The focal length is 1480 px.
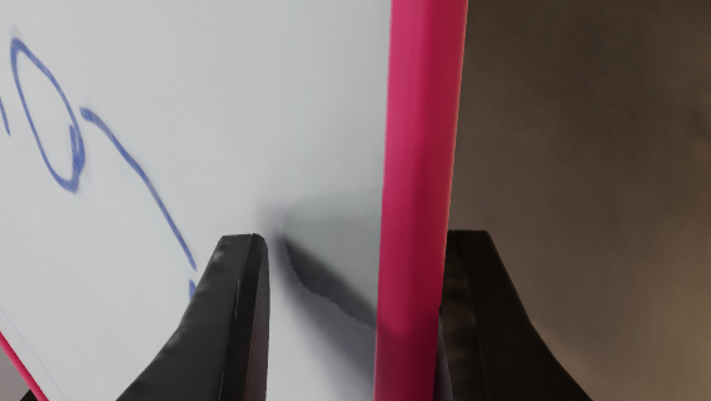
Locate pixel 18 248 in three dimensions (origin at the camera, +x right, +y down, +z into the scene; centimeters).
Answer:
(-6.9, 1.0, 30.2)

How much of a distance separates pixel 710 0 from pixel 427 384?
7.8 cm

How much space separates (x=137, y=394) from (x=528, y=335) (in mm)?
42

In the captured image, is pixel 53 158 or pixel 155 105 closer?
pixel 155 105

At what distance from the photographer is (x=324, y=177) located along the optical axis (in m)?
0.164

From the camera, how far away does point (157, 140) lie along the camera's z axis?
0.673 ft

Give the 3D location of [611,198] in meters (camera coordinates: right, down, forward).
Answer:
(0.046, 0.000, 0.267)

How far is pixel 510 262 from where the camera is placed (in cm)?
31.8

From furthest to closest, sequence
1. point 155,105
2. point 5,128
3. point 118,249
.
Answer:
1. point 5,128
2. point 118,249
3. point 155,105

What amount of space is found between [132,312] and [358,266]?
9.4cm

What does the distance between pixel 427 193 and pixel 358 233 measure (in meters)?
0.017

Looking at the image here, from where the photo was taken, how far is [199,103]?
18.6 centimetres

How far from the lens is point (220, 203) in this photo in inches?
7.66

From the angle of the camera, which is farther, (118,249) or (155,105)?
(118,249)

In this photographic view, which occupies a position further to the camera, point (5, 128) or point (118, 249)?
point (5, 128)

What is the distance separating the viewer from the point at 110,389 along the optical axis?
286 mm

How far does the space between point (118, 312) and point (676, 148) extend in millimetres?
99

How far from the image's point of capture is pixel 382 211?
154 mm

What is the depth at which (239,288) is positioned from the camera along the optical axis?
16.7 cm

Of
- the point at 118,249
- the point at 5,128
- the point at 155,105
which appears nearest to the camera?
the point at 155,105

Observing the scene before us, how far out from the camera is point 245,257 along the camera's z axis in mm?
174

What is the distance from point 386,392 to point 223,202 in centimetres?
3.7

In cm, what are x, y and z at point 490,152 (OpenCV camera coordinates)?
(2.7, -1.0, 29.9)
